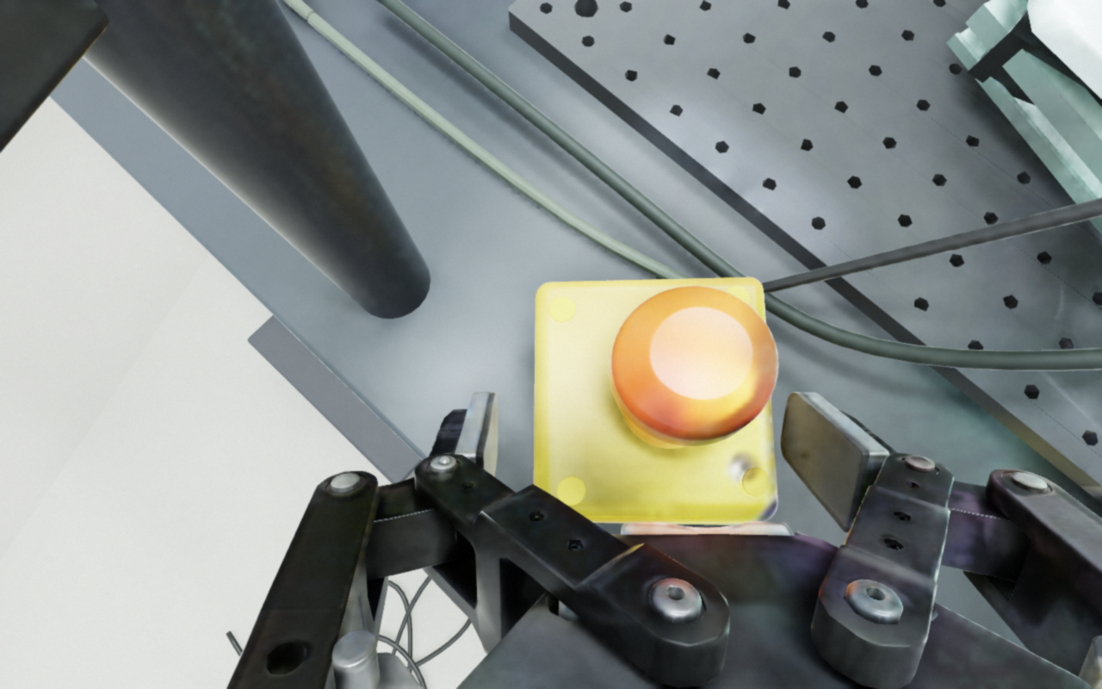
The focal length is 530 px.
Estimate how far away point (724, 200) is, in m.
0.228
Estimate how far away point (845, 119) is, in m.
0.228
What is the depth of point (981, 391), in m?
0.203
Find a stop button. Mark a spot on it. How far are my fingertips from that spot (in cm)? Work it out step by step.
Where the fingertips would meet: at (633, 403), depth ≈ 17.1 cm
Stop button: at (675, 370), depth ≈ 12.0 cm
Forward = object depth − fingertip depth = 12.0 − 17.1 = -5.1 cm
Right of the fingertips ≈ 0.2 cm
Down from the fingertips ≈ -1.3 cm
Straight-line distance = √(forward² + right² + down²) = √((-5.1)² + 0.2² + (-1.3)²) = 5.3 cm
